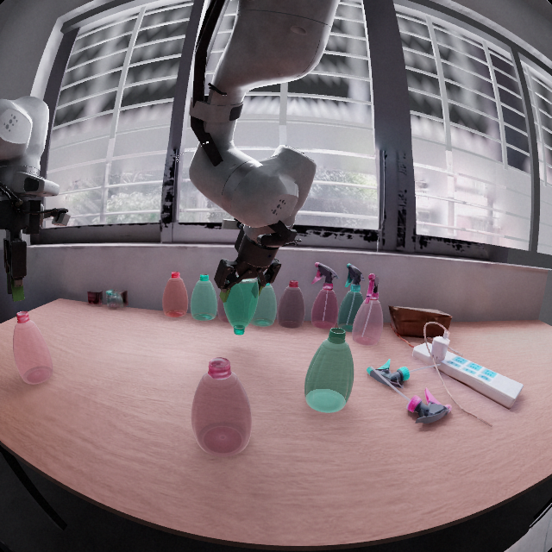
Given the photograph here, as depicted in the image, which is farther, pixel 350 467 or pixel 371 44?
pixel 371 44

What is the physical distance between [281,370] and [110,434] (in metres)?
0.355

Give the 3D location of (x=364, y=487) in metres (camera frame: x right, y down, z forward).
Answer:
(0.110, 0.264, 0.246)

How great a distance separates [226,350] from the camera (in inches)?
23.79

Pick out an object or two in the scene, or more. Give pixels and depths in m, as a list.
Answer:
- white power strip [473, 377]: 0.438 m
- teal empty bottle [241, 294]: 0.569 m
- window [389, 70]: 0.738 m
- teal sprayer [404, 370]: 0.485 m

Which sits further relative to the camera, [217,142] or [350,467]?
[217,142]

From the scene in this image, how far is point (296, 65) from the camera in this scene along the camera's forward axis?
22.2 centimetres

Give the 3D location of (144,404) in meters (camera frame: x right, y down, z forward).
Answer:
(-0.221, 0.215, 0.375)

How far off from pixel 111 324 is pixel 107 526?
80.1 centimetres

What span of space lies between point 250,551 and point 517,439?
2.901 feet

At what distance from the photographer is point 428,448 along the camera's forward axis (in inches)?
11.80

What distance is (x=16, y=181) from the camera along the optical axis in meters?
0.262

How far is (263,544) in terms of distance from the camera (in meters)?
0.172

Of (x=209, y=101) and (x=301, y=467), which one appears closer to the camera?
(x=301, y=467)

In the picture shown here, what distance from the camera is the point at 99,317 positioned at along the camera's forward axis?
69.2cm

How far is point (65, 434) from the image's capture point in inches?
10.12

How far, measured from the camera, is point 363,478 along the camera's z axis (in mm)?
262

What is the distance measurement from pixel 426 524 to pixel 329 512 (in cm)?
11.9
